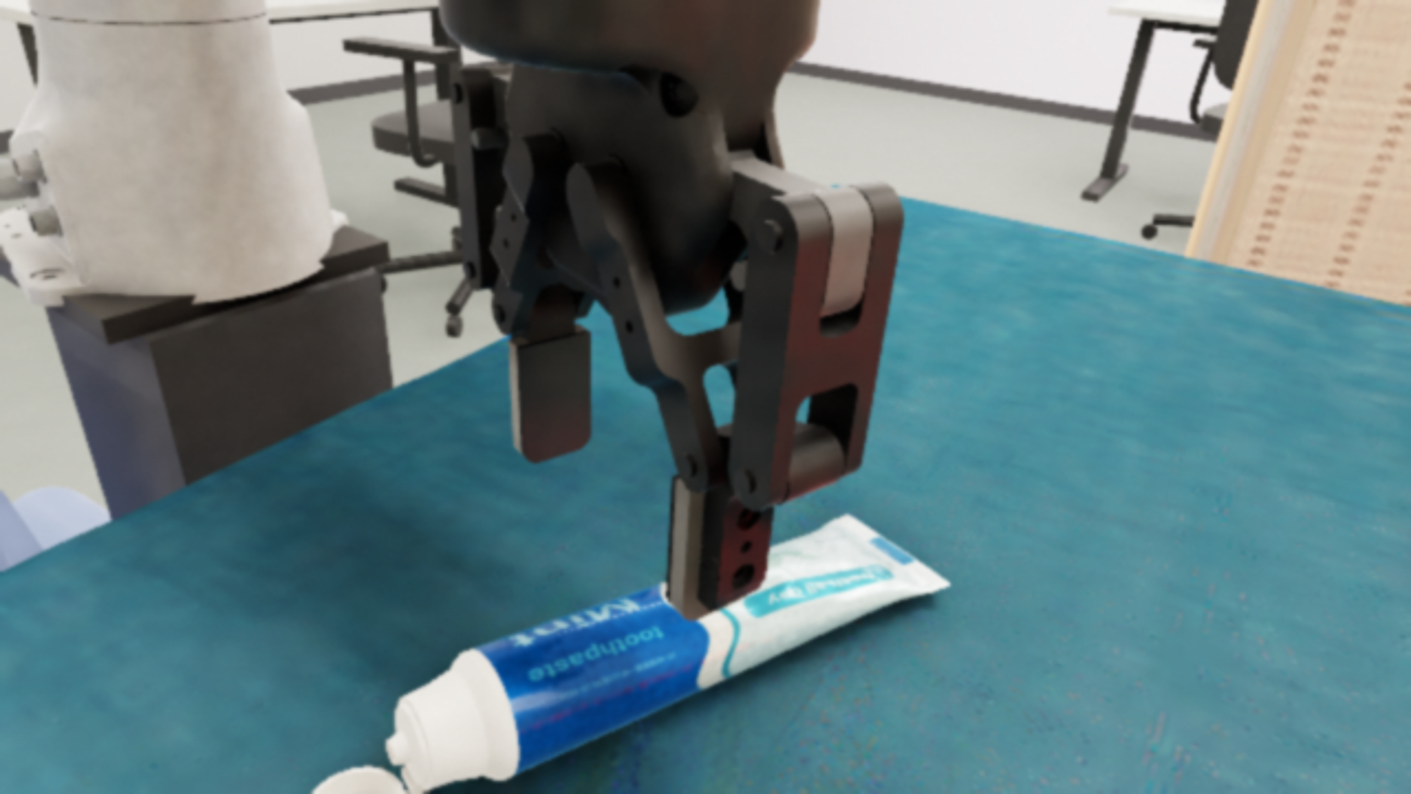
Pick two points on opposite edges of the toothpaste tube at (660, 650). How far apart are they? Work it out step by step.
Real size: about 3.4 cm
Opposite edges: (635, 591), (681, 699)
Apparent size = sqrt((681 - 635)^2 + (699 - 591)^2) = 117 px
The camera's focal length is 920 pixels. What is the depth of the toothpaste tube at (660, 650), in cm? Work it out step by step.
Depth = focal length * real size / apparent size = 920 * 3.4 / 117 = 26.7 cm
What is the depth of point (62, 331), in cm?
55.3
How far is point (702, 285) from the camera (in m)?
0.19
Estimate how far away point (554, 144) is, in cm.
19.7
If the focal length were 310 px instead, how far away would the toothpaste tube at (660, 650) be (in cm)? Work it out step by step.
Depth = focal length * real size / apparent size = 310 * 3.4 / 117 = 9.0 cm
